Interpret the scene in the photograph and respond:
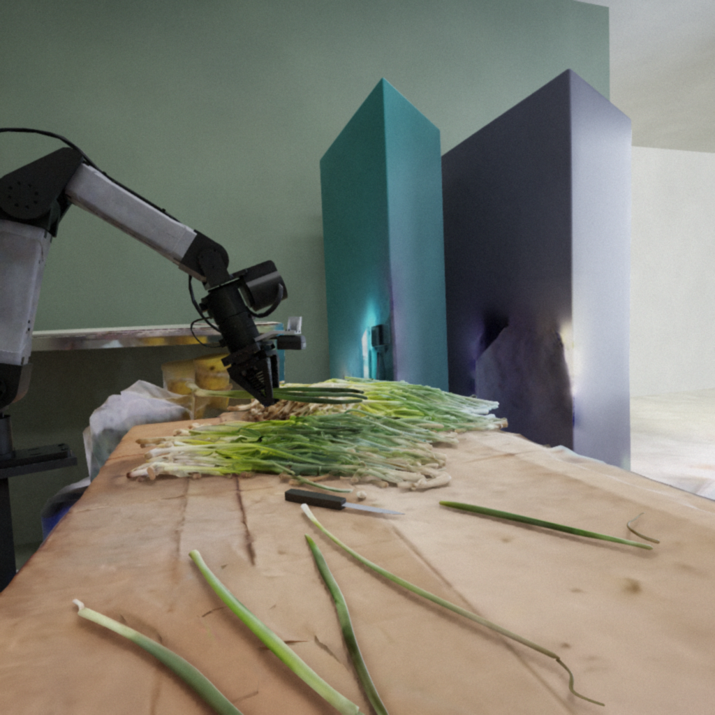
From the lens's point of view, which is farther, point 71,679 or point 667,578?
point 667,578

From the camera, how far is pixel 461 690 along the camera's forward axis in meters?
0.31

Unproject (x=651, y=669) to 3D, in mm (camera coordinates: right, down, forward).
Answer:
(193, 205, 316)

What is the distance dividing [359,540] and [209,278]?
1.506 ft

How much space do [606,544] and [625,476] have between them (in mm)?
277

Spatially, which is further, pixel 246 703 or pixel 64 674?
pixel 64 674

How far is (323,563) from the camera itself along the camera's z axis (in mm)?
462

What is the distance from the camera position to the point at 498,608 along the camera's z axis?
391 mm

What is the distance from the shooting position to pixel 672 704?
0.29 m

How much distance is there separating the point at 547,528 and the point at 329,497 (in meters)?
0.26

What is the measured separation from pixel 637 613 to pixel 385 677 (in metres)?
0.21

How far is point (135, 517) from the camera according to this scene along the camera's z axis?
24.65 inches

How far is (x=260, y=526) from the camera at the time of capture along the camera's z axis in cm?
57.4

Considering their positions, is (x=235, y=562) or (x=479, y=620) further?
(x=235, y=562)

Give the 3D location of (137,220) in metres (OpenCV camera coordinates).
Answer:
(-0.330, -0.206, 0.723)

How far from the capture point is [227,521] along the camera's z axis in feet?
1.99

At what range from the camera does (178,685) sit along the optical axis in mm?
322
